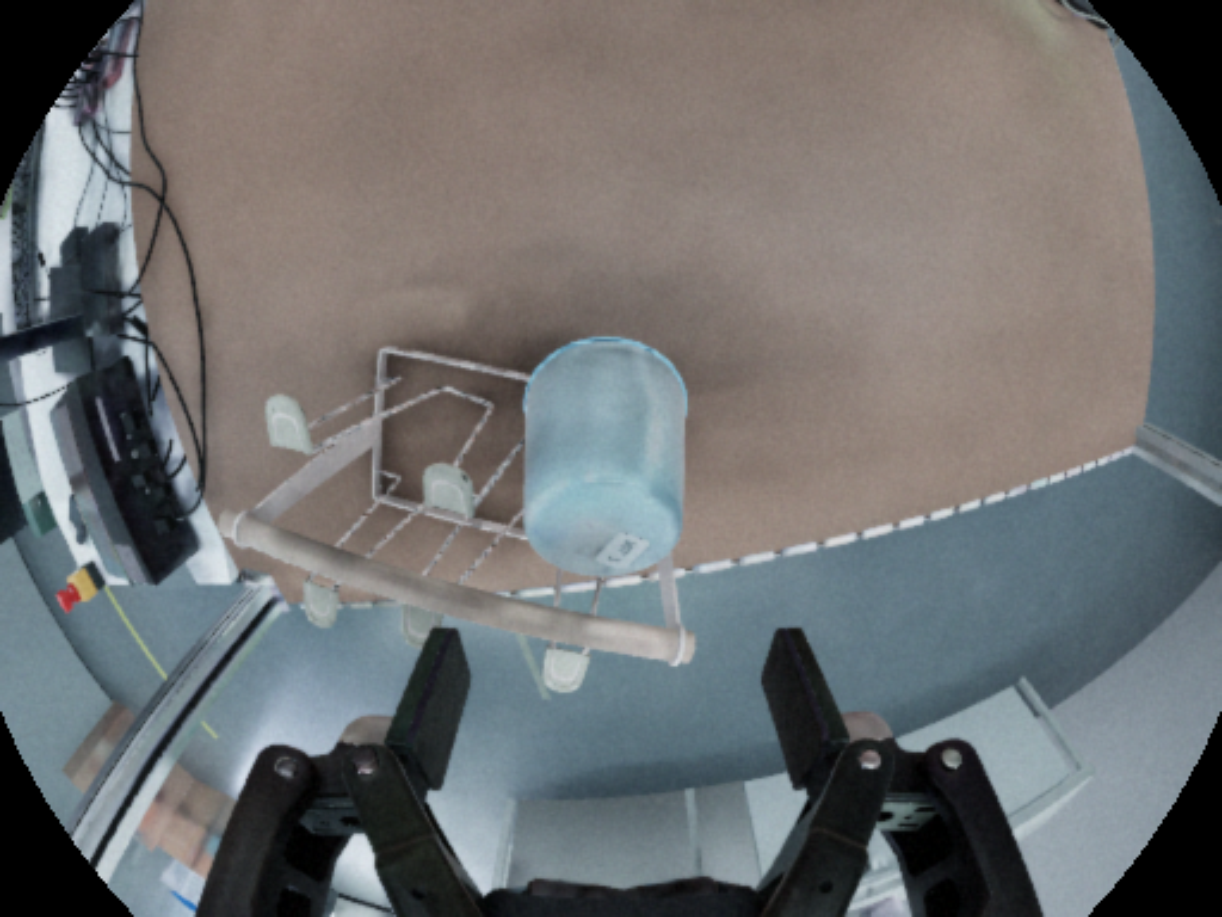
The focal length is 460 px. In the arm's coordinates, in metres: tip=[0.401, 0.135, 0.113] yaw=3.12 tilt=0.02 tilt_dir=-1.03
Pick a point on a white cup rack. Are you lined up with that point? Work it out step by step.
White cup rack: at (492, 610)
Spot straight below the gripper: (617, 516)
Gap right in the picture ≈ -0.052 m
Gap up in the picture ≈ -0.037 m
Picture right, in the arm's axes = (cos(yaw), sin(yaw)) = (cos(3.12), sin(3.12)) = (-1.000, 0.022)
Picture up, in the arm's axes = (-sin(yaw), cos(yaw)) = (-0.022, -1.000)
Move = gap right * picture right + gap up * picture up = -0.052 * (-1.000, 0.022) + (-0.037) * (-0.022, -1.000) = (0.053, 0.036) m
New position = tip + move = (0.401, 0.135) + (0.053, 0.036) = (0.454, 0.171) m
Length of the move = sqrt(0.053^2 + 0.036^2) = 0.064 m
Lined up (within 0.02 m)? 0.064 >= 0.02, so no
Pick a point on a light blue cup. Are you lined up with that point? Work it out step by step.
Light blue cup: at (636, 483)
Spot straight below the gripper: (617, 516)
Gap right in the picture ≈ 0.007 m
Gap up in the picture ≈ 0.017 m
Picture right, in the arm's axes = (cos(yaw), sin(yaw)) = (cos(3.12), sin(3.12)) = (-1.000, 0.022)
Picture up, in the arm's axes = (-sin(yaw), cos(yaw)) = (-0.022, -1.000)
Move = gap right * picture right + gap up * picture up = 0.007 * (-1.000, 0.022) + 0.017 * (-0.022, -1.000) = (-0.007, -0.017) m
New position = tip + move = (0.401, 0.135) + (-0.007, -0.017) = (0.394, 0.118) m
Length of the move = sqrt((-0.007)^2 + (-0.017)^2) = 0.018 m
Lined up (within 0.02 m)? 0.018 < 0.02, so yes
